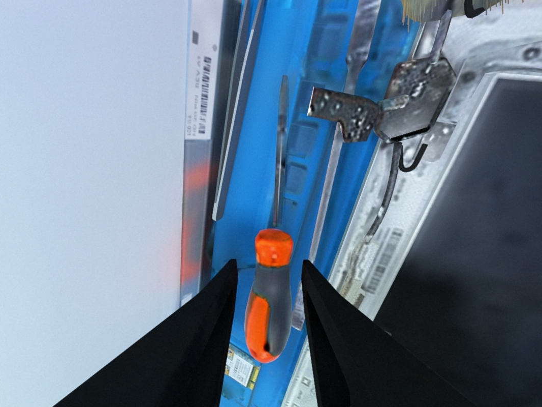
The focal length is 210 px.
Q: the orange screwdriver at [267, 281] vs the metal spudger at [364, 13], which is further away
Reply in plain English.
A: For the orange screwdriver at [267, 281] versus the metal spudger at [364, 13], the deeper object is the orange screwdriver.
Q: Give me the depth of the long thin strip at [234, 116]. Roughly is fine. Reply in plain English.
A: Seen from the camera, the long thin strip at [234, 116] lies at a depth of 10 cm.
Q: I'm wondering how far the long thin strip at [234, 116] is from the orange screwdriver at [267, 281]. Roughly is fine. Reply in plain English.
A: Measured in 3D, the distance from the orange screwdriver at [267, 281] to the long thin strip at [234, 116] is 8 cm.
Q: If I'm looking through this camera, how far away is the spot at [460, 340]? Roughly is fine. Reply in plain English.
A: The spot at [460, 340] lies at roughly 9 cm from the camera.
Q: Let me check the distance from the metal spudger at [364, 13] to the spot at [217, 165]. Roughly is fine. Reply in plain English.
A: As the crow flies, the metal spudger at [364, 13] to the spot at [217, 165] is 9 cm.
